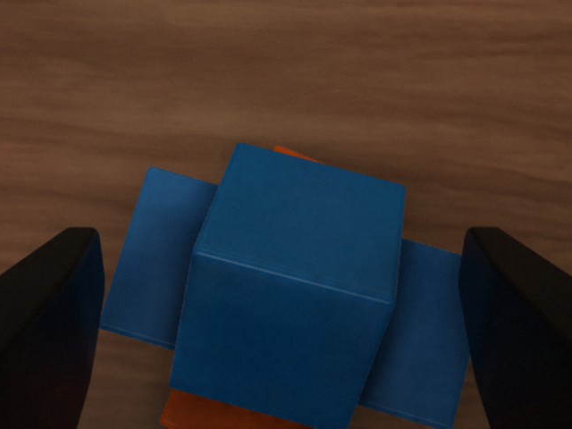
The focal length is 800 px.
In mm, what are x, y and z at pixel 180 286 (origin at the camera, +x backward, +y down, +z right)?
(-129, 12, -17)

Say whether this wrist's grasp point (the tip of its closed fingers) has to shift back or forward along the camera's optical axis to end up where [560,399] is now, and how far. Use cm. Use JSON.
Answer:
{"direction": "back", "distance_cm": 3.1}

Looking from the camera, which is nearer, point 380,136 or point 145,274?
point 145,274

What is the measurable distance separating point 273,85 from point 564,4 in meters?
0.08

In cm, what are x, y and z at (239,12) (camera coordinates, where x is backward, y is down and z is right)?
(-20.0, -5.1, -1.2)

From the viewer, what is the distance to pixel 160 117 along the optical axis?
0.20 meters

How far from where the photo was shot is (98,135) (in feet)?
0.64

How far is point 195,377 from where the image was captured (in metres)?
0.12

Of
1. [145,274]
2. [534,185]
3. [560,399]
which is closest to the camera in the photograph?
[560,399]

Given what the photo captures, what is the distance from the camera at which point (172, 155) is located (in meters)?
0.19

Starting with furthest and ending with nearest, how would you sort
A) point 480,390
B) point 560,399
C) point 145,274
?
1. point 145,274
2. point 480,390
3. point 560,399

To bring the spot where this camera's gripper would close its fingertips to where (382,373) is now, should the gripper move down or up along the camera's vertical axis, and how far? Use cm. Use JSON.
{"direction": "down", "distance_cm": 1.9}

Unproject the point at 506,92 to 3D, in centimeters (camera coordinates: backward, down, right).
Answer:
(-19.8, -3.0, 5.4)

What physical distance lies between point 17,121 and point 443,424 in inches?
4.96

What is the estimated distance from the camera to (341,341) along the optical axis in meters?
0.12

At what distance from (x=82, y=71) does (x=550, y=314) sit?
143 millimetres

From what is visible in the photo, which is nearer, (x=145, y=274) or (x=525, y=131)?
(x=145, y=274)

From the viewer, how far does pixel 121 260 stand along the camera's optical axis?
130 mm

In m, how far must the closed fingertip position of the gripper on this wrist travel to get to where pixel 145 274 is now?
0.03

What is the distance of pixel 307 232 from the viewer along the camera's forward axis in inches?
4.62

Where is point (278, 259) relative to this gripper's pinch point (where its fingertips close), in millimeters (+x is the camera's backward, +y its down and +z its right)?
(2, 0, 0)

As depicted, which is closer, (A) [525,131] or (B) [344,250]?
(B) [344,250]

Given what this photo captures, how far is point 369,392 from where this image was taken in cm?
12.8

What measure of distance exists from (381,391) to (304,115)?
8.7 cm

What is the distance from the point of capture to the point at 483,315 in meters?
0.10

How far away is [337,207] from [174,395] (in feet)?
0.19
